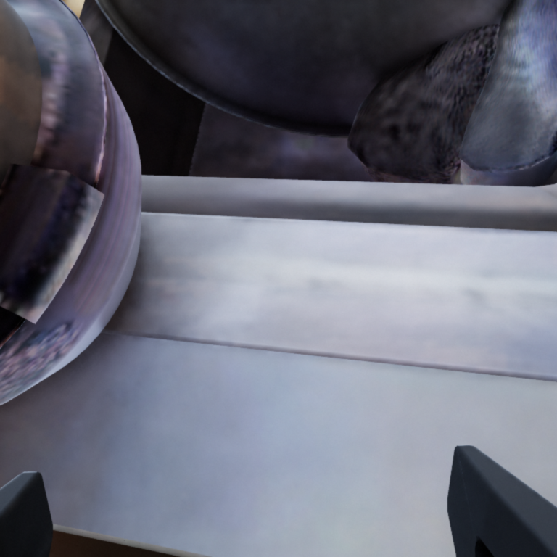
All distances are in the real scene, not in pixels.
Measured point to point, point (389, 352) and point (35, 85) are 12.5 cm apart.
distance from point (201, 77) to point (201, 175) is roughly 7.6 cm
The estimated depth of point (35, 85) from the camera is 17.1 cm.
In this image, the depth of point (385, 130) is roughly 26.5 cm.
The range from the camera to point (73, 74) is 18.1 cm.
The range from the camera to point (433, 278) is 21.3 cm.
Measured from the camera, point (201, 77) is 29.6 cm away.
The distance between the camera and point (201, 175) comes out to 36.3 cm.
